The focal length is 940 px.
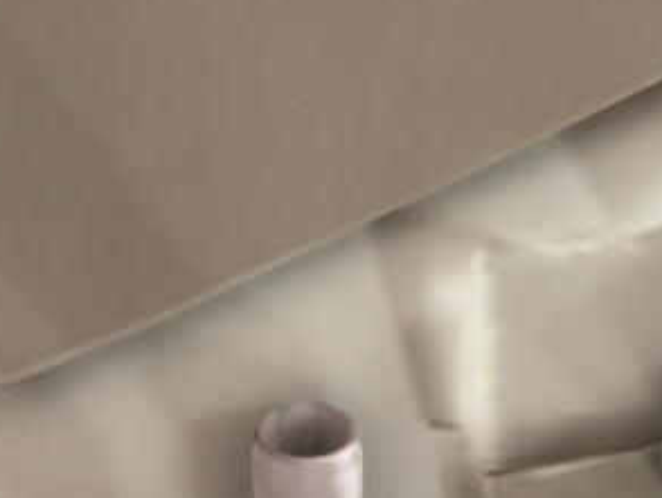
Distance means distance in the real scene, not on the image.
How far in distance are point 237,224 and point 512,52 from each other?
0.038 meters

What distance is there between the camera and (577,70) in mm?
108

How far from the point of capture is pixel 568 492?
0.133m

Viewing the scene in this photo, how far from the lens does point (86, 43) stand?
0.355 feet

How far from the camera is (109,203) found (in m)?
0.116

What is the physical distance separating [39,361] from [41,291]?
1.0cm

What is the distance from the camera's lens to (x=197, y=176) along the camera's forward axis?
11.5cm

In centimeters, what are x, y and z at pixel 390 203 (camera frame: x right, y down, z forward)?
(0.7, -0.5, 11.5)

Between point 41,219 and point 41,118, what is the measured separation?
13 millimetres

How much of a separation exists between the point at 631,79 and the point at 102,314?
0.071 meters

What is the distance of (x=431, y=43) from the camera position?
0.108 meters

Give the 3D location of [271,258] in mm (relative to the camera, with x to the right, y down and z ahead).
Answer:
(-8, 1, 119)

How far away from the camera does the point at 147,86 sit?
0.110 m

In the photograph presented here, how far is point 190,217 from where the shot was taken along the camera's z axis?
117mm

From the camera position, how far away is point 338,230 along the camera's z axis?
0.117 meters

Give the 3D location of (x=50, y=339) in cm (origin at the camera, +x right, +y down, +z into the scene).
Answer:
(-3.7, 1.2, 12.3)
